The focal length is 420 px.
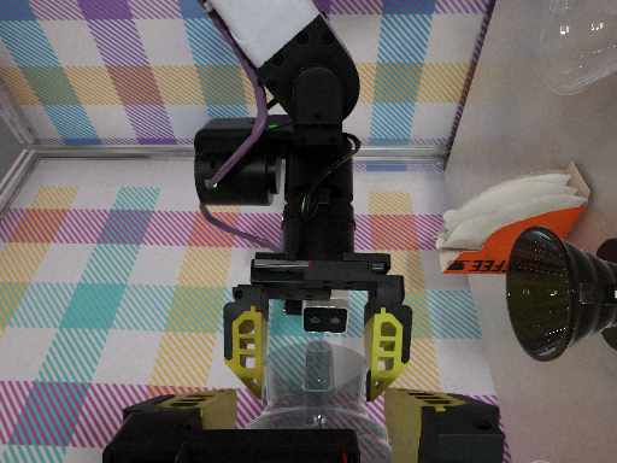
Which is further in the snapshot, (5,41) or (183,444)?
(5,41)

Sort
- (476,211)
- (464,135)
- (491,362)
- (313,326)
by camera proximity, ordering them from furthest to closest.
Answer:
(464,135)
(491,362)
(476,211)
(313,326)

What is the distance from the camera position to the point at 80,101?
884mm

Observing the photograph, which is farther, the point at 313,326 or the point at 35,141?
the point at 35,141

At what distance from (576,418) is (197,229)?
66.0cm

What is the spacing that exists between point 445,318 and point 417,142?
414 mm

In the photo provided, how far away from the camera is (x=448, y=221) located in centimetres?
48.7

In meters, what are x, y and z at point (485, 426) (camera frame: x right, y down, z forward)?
(0.056, 0.062, 0.134)

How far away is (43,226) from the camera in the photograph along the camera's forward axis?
32.96 inches

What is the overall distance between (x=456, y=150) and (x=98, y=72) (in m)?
0.714

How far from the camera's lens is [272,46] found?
284 mm

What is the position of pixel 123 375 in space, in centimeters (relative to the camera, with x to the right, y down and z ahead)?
(-28.3, 22.0, 64.8)

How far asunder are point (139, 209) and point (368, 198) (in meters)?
0.467

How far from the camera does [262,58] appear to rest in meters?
0.288

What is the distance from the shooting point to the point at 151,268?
30.35 inches

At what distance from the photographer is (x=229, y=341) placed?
0.288 meters

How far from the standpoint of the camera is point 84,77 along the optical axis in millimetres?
839
